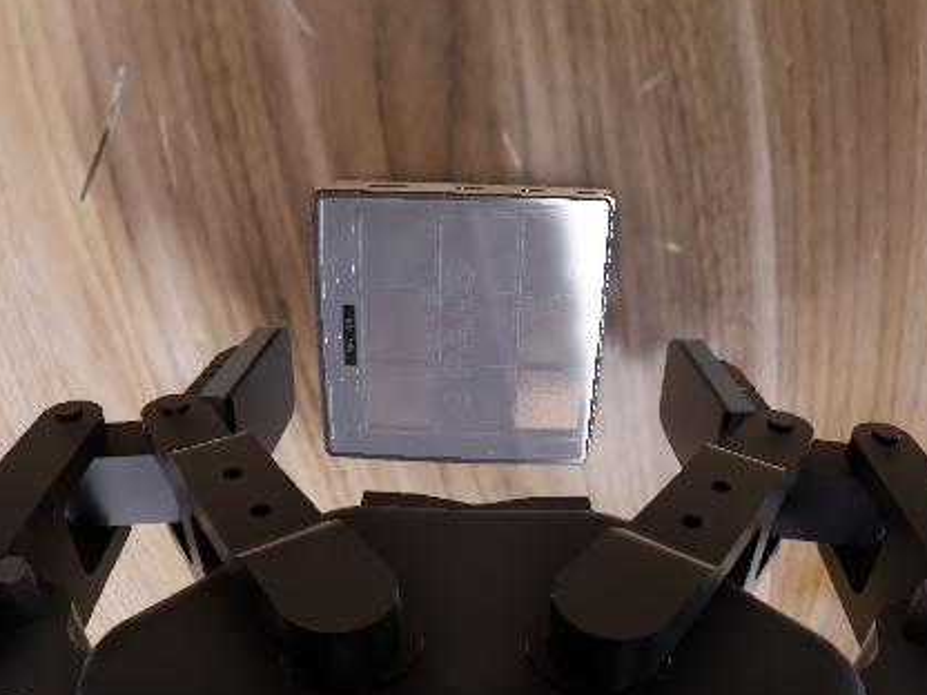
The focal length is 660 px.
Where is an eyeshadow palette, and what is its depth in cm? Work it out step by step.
Pixel: (424, 272)
Endpoints: (314, 319), (603, 327)
Apparent span = sqrt((603 - 314)^2 + (327 - 319)^2) = 289 px
True span: about 6.7 cm
Depth = focal length * true span / apparent span = 660 * 6.7 / 289 = 15.3 cm
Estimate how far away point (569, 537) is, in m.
0.076
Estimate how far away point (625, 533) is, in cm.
6.5
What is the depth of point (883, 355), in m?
0.170
